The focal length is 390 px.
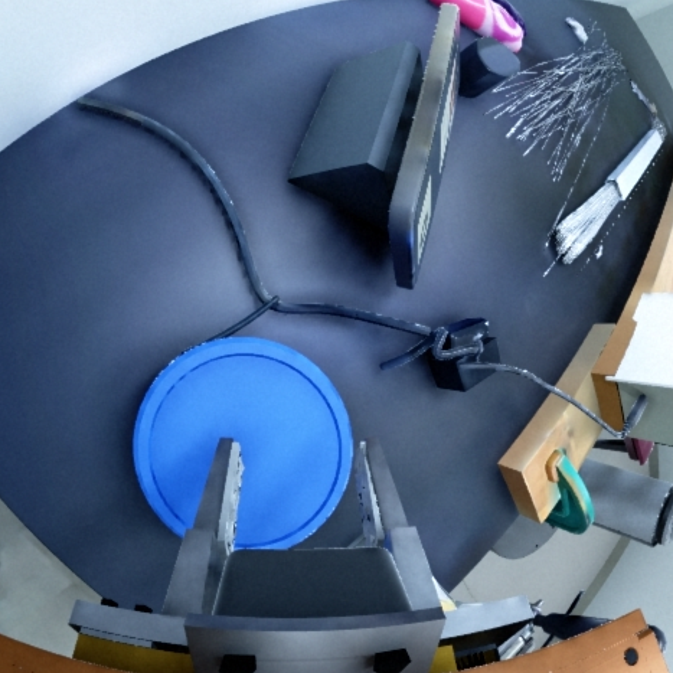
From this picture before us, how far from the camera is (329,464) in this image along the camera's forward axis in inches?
6.49

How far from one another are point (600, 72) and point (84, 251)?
25.92 inches

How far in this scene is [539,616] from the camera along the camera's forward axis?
0.578 ft

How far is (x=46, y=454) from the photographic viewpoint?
0.139 m

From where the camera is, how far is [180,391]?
139 millimetres

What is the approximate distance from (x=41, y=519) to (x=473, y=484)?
0.873 feet

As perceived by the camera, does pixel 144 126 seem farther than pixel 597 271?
No

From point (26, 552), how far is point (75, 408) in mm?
1072

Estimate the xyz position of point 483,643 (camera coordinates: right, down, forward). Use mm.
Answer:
(36, 68, 64)

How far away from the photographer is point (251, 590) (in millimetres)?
38

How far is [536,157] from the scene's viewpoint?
284mm

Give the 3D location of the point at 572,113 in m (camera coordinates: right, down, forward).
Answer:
(0.264, -0.246, 0.325)

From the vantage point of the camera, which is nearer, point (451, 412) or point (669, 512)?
point (451, 412)

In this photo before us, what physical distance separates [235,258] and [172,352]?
54mm

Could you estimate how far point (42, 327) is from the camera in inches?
5.52

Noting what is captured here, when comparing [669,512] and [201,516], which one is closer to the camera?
[201,516]

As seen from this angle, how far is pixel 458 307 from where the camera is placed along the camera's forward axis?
0.779ft
